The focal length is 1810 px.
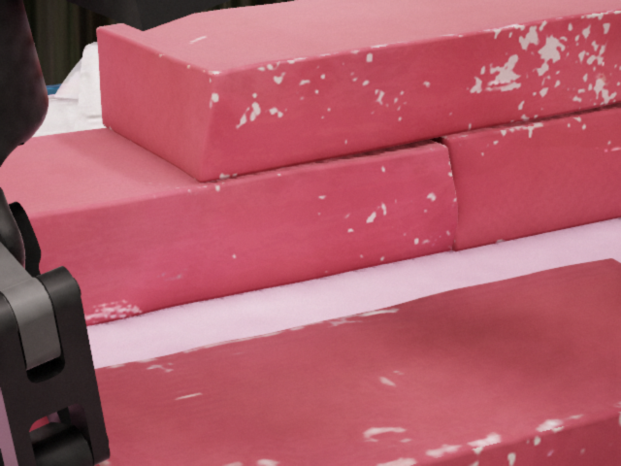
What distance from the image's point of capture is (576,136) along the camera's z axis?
0.873m

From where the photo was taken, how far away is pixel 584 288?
25.49 inches

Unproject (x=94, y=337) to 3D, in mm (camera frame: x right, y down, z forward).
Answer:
(-90, 43, 750)

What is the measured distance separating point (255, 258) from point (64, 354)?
0.362 metres

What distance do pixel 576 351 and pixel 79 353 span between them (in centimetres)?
21.0

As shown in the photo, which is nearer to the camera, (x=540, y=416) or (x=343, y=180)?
(x=540, y=416)

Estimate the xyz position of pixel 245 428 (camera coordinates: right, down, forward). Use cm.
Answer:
(-1.9, 5.8, 53.4)

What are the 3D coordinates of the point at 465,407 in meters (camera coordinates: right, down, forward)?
(0.047, 0.053, 0.548)

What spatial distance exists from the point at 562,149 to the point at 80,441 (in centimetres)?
46.2

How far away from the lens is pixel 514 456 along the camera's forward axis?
0.529 m

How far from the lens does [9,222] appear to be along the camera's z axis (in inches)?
17.56

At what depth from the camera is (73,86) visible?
44.11 inches

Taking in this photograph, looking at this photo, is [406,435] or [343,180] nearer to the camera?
[406,435]

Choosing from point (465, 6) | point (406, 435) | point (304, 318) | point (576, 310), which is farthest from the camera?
point (465, 6)

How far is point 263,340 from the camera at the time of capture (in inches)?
23.70

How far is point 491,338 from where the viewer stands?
60.2 cm

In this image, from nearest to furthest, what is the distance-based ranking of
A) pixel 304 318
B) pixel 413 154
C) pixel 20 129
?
pixel 20 129
pixel 304 318
pixel 413 154

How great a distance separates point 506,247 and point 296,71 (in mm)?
148

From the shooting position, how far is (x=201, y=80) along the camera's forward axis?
2.517 feet

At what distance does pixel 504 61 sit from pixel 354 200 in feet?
0.323

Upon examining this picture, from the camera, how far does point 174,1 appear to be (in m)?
0.447

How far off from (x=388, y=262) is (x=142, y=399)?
29.5 cm

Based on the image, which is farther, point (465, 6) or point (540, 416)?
point (465, 6)
